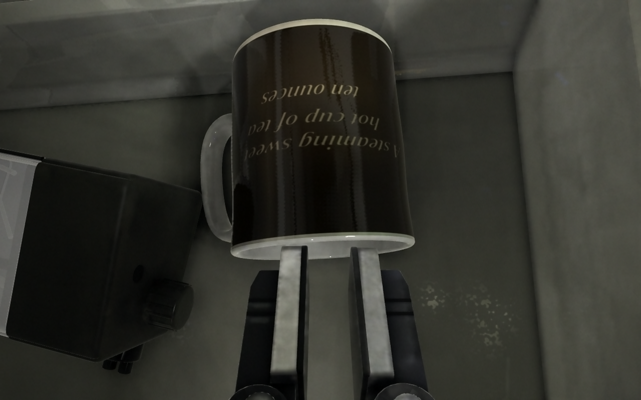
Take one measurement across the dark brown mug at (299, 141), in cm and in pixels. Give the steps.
Physical size ≈ 12.9 cm
Edges: (285, 22), (313, 259)
Size in the image = √((313 − 285)² + (259 − 22)²) = 239 px
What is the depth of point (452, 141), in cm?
27.7
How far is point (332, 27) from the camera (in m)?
0.210
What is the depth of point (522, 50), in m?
0.260
